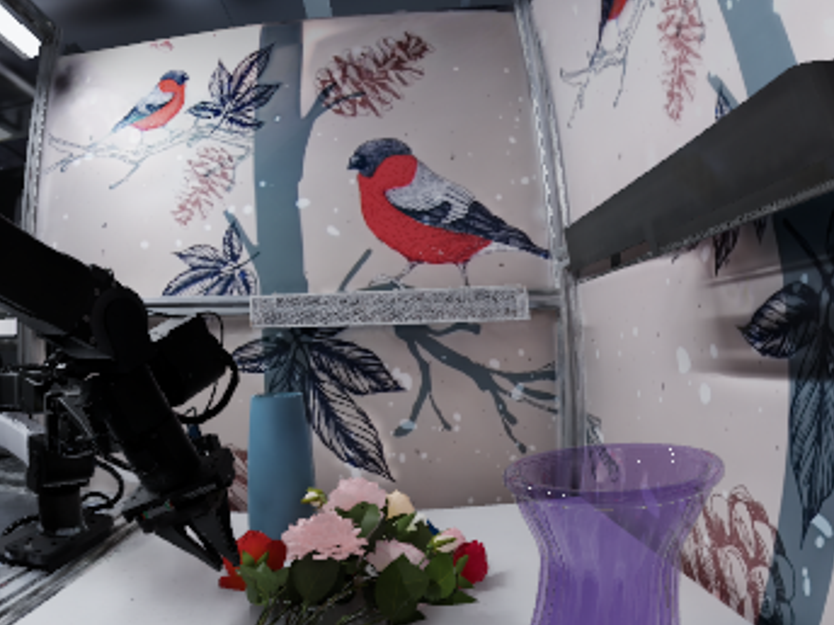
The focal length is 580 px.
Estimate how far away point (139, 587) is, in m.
0.575
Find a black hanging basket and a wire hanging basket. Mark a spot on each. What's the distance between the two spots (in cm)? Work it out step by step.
Black hanging basket: pixel (791, 148), depth ≈ 20.0 cm
Wire hanging basket: pixel (255, 313), depth ≈ 92.9 cm
Offset across the image ≈ 35.4 cm
Depth offset = 92.9 - 20.0 = 72.9 cm
Total distance = sqrt(offset across the image^2 + depth offset^2) = sqrt(35.4^2 + 72.9^2) = 81.0 cm
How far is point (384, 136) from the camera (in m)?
1.036
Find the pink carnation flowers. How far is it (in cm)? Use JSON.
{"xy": [333, 524], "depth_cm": 51.5}
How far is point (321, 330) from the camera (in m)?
1.008
